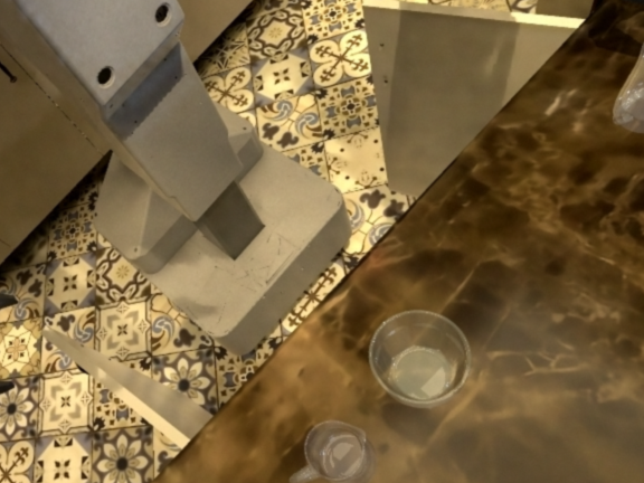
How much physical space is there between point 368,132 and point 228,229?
0.683 m

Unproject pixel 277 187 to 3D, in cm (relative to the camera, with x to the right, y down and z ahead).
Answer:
(-12.8, -14.3, 156.2)

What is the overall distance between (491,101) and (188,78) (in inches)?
22.89

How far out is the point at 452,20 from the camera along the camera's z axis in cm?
106.5

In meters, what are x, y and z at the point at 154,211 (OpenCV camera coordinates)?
(-0.422, -0.075, 1.403)

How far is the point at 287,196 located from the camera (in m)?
1.545

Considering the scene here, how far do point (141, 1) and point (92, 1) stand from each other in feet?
0.259

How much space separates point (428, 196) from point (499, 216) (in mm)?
70

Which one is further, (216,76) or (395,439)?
(216,76)

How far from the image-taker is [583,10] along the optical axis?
1.060 meters

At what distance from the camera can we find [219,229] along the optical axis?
135.8 cm

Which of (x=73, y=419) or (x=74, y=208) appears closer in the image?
(x=73, y=419)

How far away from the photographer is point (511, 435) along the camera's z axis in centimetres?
55.1

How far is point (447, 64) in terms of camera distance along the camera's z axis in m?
1.164

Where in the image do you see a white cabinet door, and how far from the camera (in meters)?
(171,412), 0.980 meters

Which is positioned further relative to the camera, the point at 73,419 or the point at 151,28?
the point at 73,419

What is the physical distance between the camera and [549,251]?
2.021 feet

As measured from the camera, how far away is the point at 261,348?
5.406 ft
